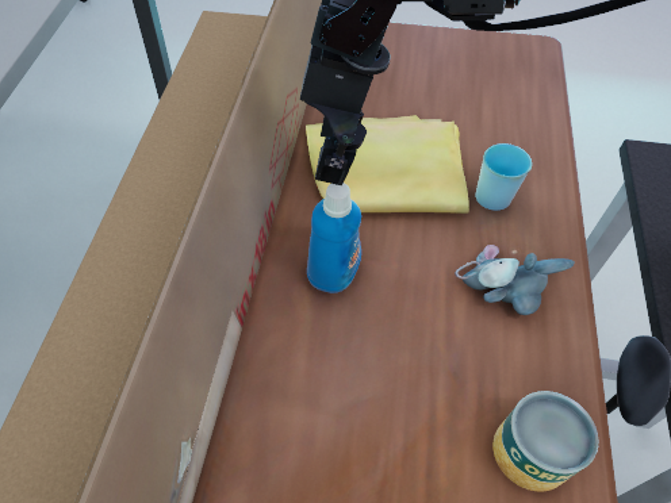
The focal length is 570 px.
I'm checking: the grey plush toy at pixel x=512, y=290 further than 27 centimetres from the camera?

yes

How far is the grey plush toy at pixel x=512, y=290 away from the blue detergent bottle at pixel x=334, y=261? Roughly is fine. Don't use digits.

eighteen centimetres

Let me know the depth of the light blue cup at pixel x=505, y=161. Roughly is fine. Don't use digits.

sixty-five centimetres

Looking at this photo, what's the depth of the cardboard box at pixel x=123, y=346? Roughly is fine. Don't use digits.

fifty-seven centimetres

From this vantage point, how far off is point x=186, y=459? Roughly is fine. Don't use digits.

forty-four centimetres

From this vantage point, how far off is the blue detergent bottle at pixel x=334, y=261? Roughly is fine. Don't use digits.

fifty-four centimetres

